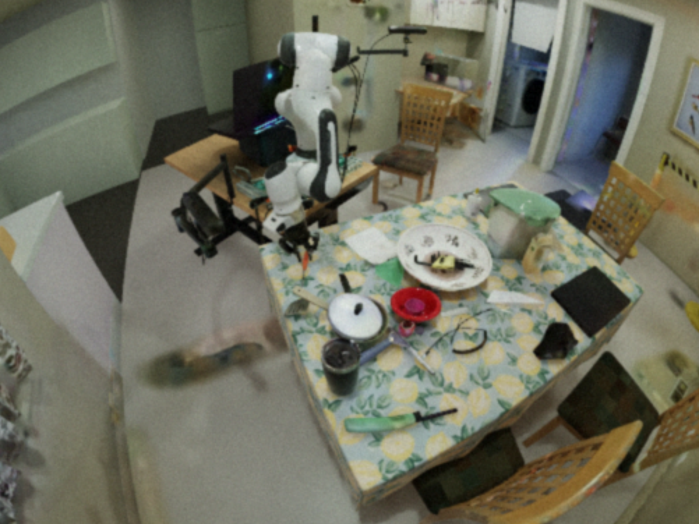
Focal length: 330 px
Range to the large white patterned bowl at (423, 234)?
Options: 47.7 centimeters | 120.3 centimeters | 191.0 centimeters | 75.8 centimeters
Answer: 120.3 centimeters
Give me the range from the camera to the green handled utensil at (392, 421).
Options: 72.5 centimeters | 208.0 centimeters | 103.0 centimeters | 146.4 centimeters
Answer: 72.5 centimeters
How far away from the viewer does the chair at (469, 481) sit?
Options: 211.8 centimeters | 134.2 centimeters | 334.2 centimeters | 85.1 centimeters
Answer: 85.1 centimeters
Is the green lidded container at (529, 208) further back in the scene than pixel (373, 226)?
Options: Yes | No
Answer: No
The green lidded container at (529, 208) to the green handled utensil at (392, 421), how far?
Options: 46.4 centimeters | 15.2 centimeters | 80.9 centimeters | 26.6 centimeters
Answer: 80.9 centimeters
How far is pixel (440, 278) from where the picture was taken?
Options: 108.6 centimeters | 76.4 centimeters
Answer: 108.6 centimeters
